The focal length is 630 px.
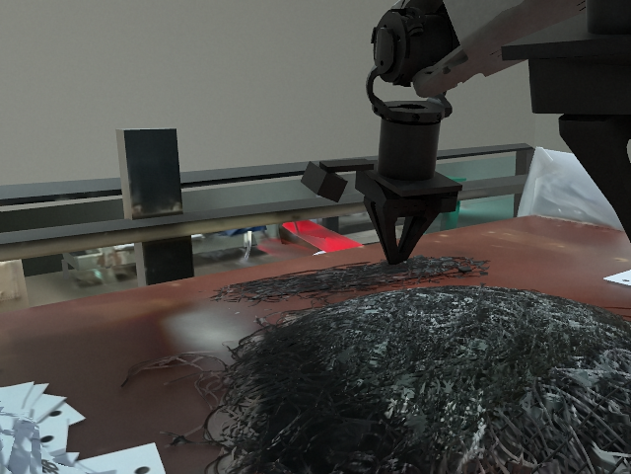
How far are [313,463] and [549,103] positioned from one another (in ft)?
0.652

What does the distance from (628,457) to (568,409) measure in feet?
0.113

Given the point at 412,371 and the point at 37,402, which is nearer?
the point at 412,371

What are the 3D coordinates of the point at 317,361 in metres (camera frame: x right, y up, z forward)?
(0.002, -0.076, 0.386)

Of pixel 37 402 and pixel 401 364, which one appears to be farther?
pixel 37 402

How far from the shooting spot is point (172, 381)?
40.7 centimetres

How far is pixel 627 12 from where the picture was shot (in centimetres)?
21.7

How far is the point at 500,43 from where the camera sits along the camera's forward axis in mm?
525

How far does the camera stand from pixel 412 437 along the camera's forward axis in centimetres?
30.8

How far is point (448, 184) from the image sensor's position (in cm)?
59.5

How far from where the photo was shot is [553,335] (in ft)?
1.248

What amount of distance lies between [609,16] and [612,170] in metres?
0.057

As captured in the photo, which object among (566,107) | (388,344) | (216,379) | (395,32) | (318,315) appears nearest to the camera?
(566,107)

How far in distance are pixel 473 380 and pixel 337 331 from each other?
0.105m

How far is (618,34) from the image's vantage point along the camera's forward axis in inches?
8.75

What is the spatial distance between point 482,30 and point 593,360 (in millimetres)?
284

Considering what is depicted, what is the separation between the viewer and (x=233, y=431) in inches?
13.50

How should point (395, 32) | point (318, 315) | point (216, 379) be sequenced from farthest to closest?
point (395, 32)
point (318, 315)
point (216, 379)

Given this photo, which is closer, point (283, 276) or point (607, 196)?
point (607, 196)

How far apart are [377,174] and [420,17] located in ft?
0.492

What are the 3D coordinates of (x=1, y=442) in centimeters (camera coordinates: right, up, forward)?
(-13.7, -9.0, 27.5)

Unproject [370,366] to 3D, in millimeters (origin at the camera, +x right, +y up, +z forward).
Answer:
(31, -74, 358)

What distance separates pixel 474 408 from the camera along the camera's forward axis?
313mm
